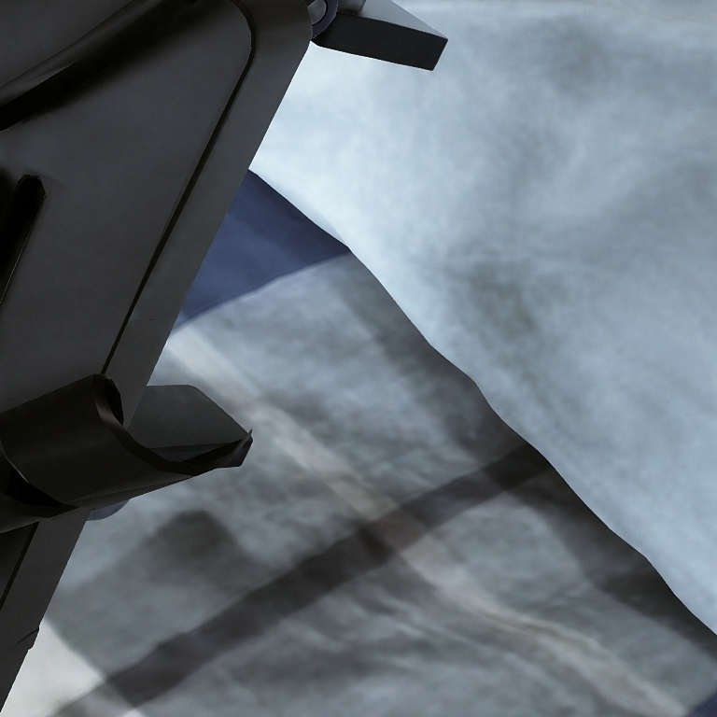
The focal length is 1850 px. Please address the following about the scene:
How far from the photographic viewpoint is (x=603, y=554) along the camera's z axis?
425 millimetres

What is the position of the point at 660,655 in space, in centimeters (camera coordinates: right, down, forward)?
(6.4, 6.3, 39.3)

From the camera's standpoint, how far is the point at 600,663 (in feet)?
1.28

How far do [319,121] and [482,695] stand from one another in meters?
0.15

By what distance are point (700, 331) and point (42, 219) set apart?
21.5 cm

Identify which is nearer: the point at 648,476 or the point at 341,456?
the point at 648,476

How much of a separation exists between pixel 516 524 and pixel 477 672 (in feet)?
0.16

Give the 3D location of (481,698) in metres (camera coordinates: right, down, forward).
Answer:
(0.025, 0.070, 0.381)

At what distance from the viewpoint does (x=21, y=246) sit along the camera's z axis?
0.627 feet

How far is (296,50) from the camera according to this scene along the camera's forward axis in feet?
0.62

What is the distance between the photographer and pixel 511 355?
1.367 ft

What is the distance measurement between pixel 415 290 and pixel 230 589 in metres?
0.09

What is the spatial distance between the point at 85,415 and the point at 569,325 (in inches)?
9.62

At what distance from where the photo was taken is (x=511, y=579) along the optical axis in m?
0.42

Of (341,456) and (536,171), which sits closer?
(536,171)

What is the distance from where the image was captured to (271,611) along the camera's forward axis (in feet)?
1.29

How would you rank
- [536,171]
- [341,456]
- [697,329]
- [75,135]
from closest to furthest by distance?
[75,135] → [697,329] → [536,171] → [341,456]

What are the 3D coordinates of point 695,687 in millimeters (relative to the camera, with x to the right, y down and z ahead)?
(70, 68, 386)

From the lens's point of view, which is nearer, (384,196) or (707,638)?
(707,638)

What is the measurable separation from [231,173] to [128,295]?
1.8cm

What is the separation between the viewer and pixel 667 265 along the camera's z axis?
38.1 centimetres

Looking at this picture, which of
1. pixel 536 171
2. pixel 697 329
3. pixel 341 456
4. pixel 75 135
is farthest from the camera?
pixel 341 456

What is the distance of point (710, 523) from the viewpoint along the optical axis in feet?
1.25
